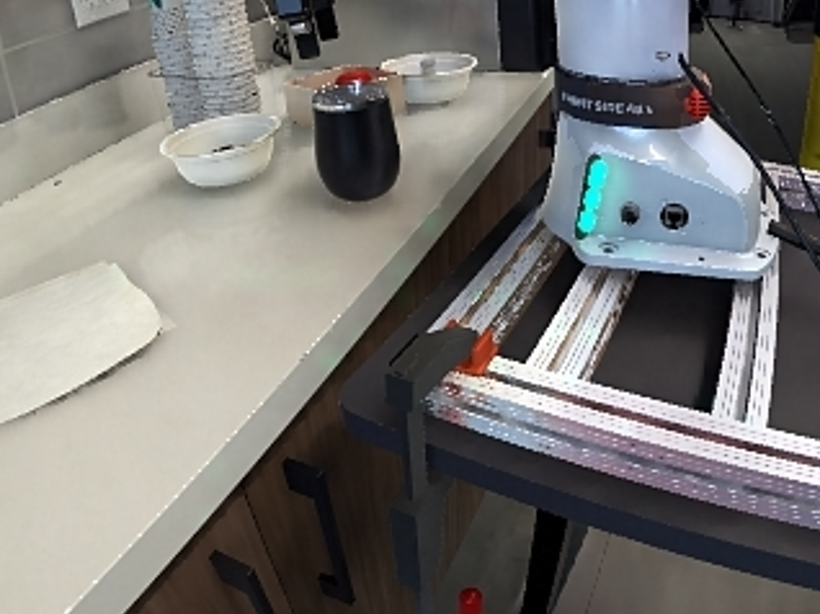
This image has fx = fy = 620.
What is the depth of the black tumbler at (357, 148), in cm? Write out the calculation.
Actual size ≈ 8.6 cm
Edges: (314, 156), (398, 141)
Apparent size = √((398 − 314)² + (156 − 141)²) = 85 px
Depth = focal length × actual size ÷ apparent size = 620 × 8.6 ÷ 85 = 62.7 cm
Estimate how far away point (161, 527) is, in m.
0.318
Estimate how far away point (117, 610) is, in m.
0.288
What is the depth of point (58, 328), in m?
0.487
